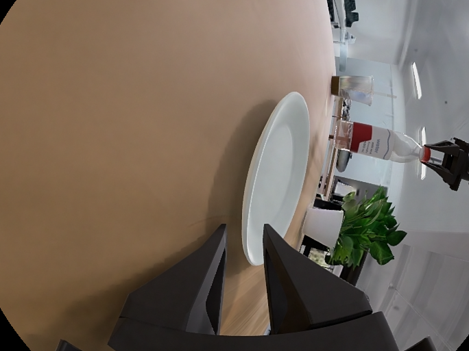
Which is the closer one to the gripper tips, the white plate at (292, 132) or the potted plant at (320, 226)? Tell me briefly.
The white plate.

Left or right: where is the point at (368, 126) relative to the jaws? Tell me briefly.
My answer: right.

Would lining up on the water bottle at (368, 139) mean heading right? Yes or no?
yes

